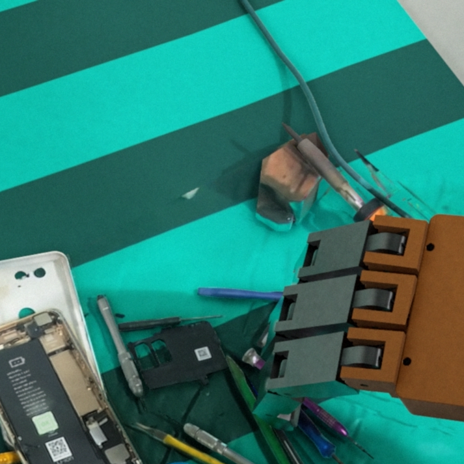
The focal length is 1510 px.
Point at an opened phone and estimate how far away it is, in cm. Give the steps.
Position in the image: (82, 438)
Endpoints: (6, 433), (99, 386)
Size in pixels = √((99 - 6)² + (433 - 386)²) = 104 px
Physical size ≈ 7.4 cm
Distance = focal length · physical size / size in pixels = 1510 · 7.4 / 104 = 107.4 cm
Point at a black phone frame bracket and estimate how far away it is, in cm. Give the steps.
Position in the image: (205, 353)
Endpoints: (141, 374), (220, 342)
Size in pixels = √((220 - 141)² + (374 - 342)²) = 85 px
Physical size ≈ 6.4 cm
Distance = focal length · physical size / size in pixels = 1510 · 6.4 / 85 = 113.7 cm
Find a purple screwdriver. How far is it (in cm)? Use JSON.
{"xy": [329, 418], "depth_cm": 105.4}
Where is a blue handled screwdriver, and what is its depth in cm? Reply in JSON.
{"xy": [325, 444], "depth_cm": 103.9}
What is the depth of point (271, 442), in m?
1.045
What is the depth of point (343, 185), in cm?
114.3
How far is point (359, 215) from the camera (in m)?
1.131
